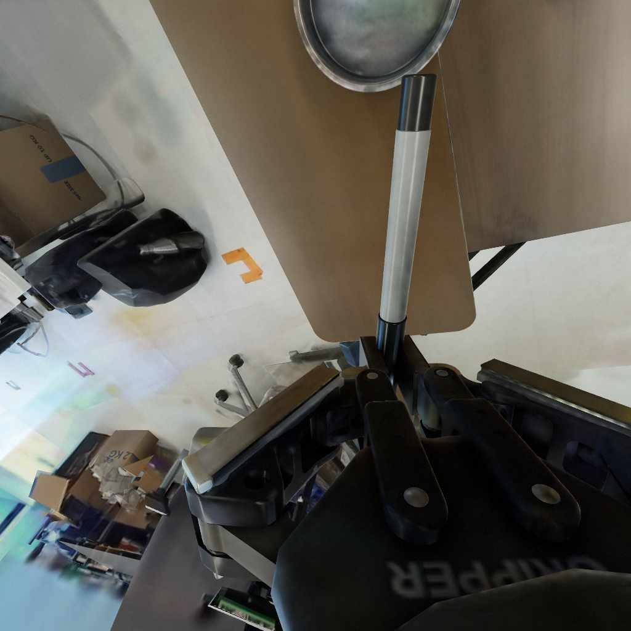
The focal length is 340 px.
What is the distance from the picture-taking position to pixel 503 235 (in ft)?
1.164

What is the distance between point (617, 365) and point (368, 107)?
58.56 inches

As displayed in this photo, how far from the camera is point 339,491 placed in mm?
79

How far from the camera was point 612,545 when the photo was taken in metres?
0.064

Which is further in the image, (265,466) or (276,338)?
(276,338)

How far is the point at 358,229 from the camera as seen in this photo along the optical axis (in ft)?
0.838

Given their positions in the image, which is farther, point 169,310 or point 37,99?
point 169,310

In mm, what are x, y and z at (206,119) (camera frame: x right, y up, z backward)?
(-342, 611, -1062)

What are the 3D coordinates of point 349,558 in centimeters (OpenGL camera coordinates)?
(0.6, -4.6, -6.4)

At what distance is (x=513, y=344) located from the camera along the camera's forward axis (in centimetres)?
127.7

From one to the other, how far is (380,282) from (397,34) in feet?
0.545

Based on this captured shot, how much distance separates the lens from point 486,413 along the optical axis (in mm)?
93

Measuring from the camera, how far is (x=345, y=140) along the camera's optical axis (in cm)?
21.8

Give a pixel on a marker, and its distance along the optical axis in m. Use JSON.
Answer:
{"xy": [405, 165], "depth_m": 0.107}

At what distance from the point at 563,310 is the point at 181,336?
1.689m

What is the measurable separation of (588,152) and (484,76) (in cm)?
11.2

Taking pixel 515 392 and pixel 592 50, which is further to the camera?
pixel 592 50

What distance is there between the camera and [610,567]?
0.060m
